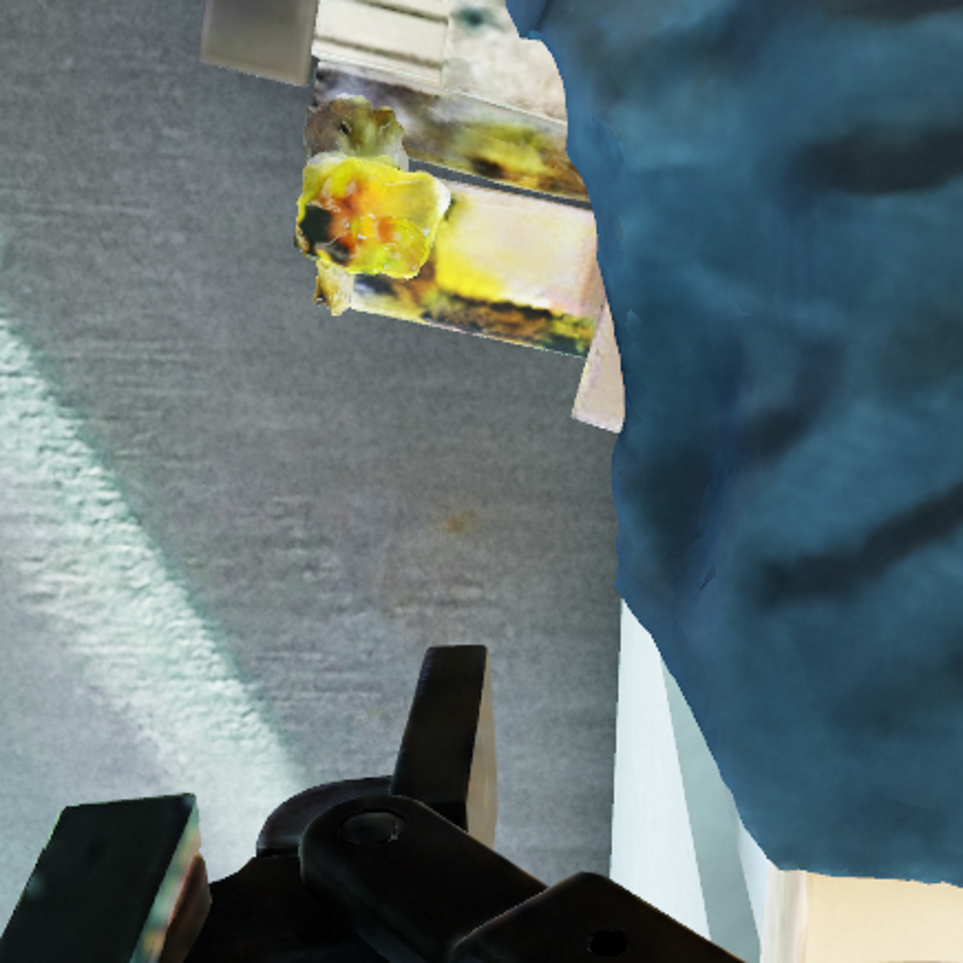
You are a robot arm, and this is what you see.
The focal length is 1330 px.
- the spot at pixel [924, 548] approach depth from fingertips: 0.051m
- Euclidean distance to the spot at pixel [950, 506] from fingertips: 0.060m
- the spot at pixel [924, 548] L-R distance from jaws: right: 0.025m
